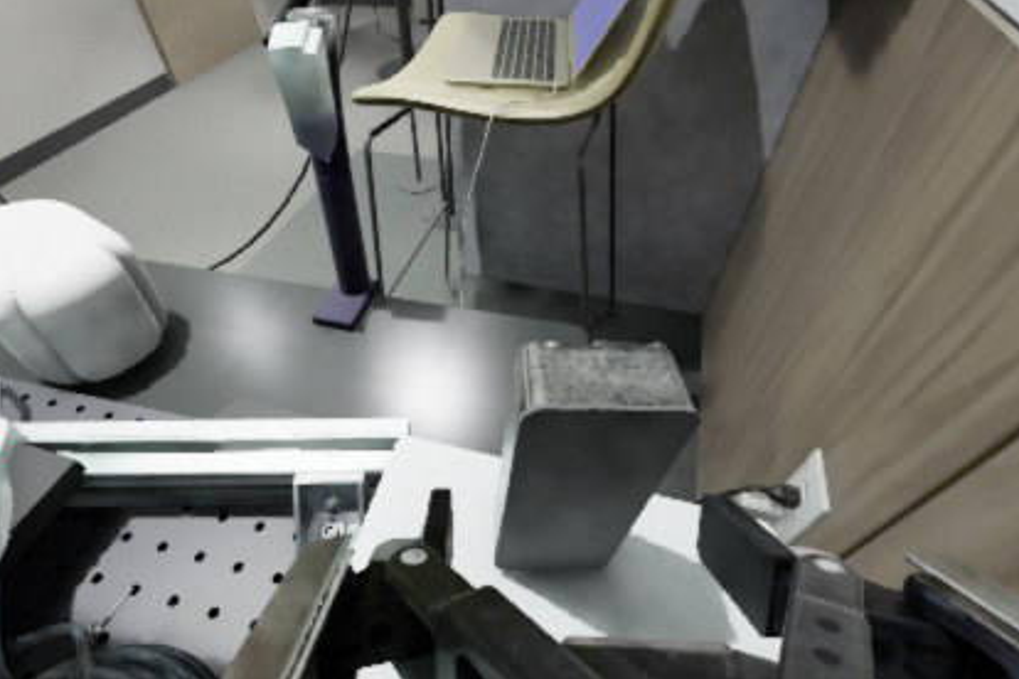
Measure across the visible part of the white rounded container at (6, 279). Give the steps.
Physical span ≈ 10.6 cm
Edge pixels: (0, 341), (110, 231)
Span in the image = √((110 − 0)² + (341 − 231)²) = 156 px
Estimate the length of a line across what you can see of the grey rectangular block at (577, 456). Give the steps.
Physical span ≈ 5.9 cm
Edge pixels: (502, 456), (679, 456)
Span in the image = 679 − 502 = 177 px
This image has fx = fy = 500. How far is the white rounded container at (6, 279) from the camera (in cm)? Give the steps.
Depth = focal length × physical span ÷ span in the image = 500 × 10.6 ÷ 156 = 34.0 cm
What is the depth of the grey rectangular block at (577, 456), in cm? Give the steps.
Depth = focal length × physical span ÷ span in the image = 500 × 5.9 ÷ 177 = 16.7 cm
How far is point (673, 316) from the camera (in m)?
1.469
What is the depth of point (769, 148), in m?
1.094
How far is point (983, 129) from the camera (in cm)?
44.1
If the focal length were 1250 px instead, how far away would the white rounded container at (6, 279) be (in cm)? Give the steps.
Depth = focal length × physical span ÷ span in the image = 1250 × 10.6 ÷ 156 = 84.9 cm
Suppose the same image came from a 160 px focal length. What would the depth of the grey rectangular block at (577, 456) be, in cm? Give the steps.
Depth = focal length × physical span ÷ span in the image = 160 × 5.9 ÷ 177 = 5.3 cm
